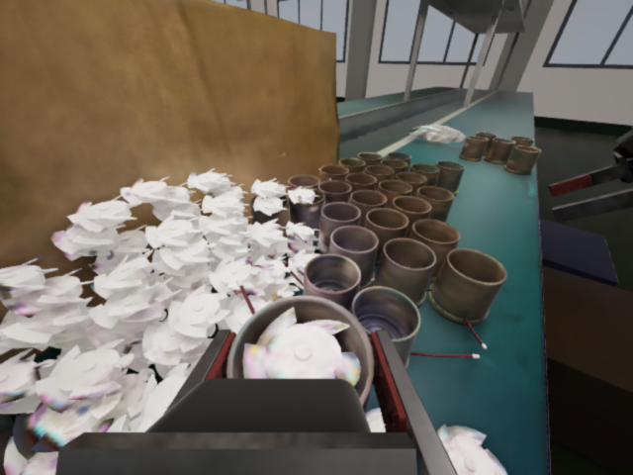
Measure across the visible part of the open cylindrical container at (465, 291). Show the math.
Actual size ≈ 8.5 cm
Endpoints: (456, 323), (477, 250)
Size in the image = √((477 − 456)² + (323 − 250)²) = 76 px
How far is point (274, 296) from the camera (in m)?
0.27
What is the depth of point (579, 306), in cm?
82.7
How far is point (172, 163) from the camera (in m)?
0.31
